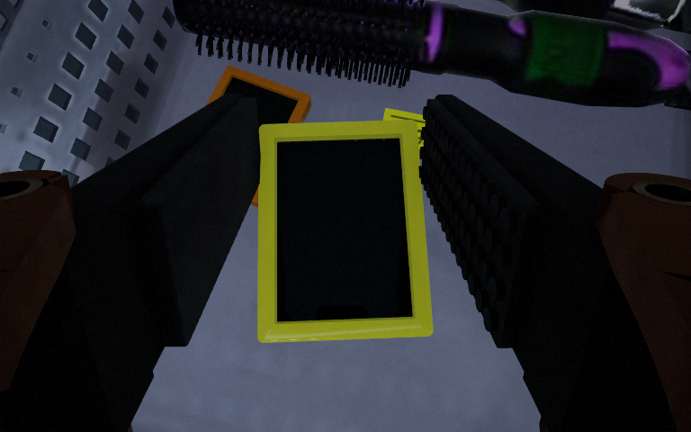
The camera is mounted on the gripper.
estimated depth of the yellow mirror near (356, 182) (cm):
11.1
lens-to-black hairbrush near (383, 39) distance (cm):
18.2
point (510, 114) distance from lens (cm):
20.4
